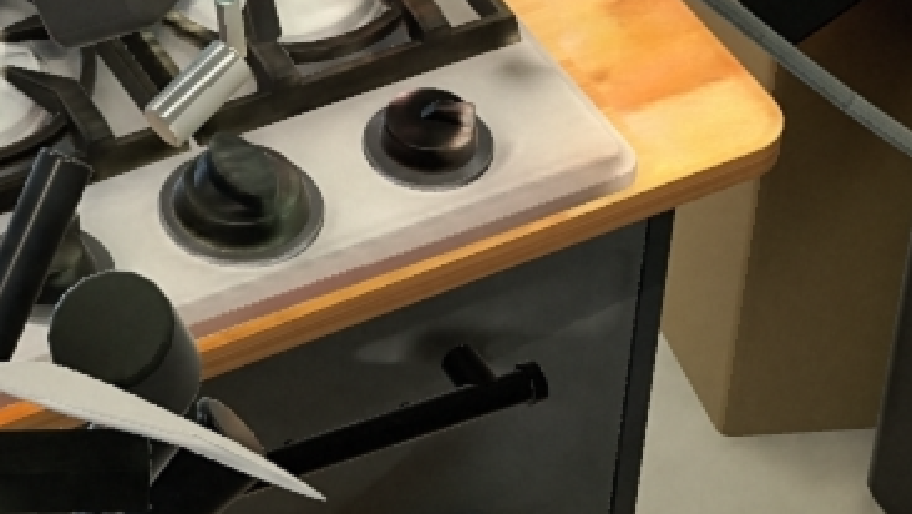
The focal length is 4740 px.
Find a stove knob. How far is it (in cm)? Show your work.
Position in the image: (260, 213)
Opposite edges: (184, 169), (303, 229)
Size in the image = √((303 - 184)² + (229 - 169)²) = 133 px
Physical size ≈ 4.8 cm
Distance from the camera = focal length · physical size / size in the image = 4740 · 4.8 / 133 = 171.1 cm
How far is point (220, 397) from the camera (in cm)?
173.4
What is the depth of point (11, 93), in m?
1.748
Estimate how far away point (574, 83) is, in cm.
178.4
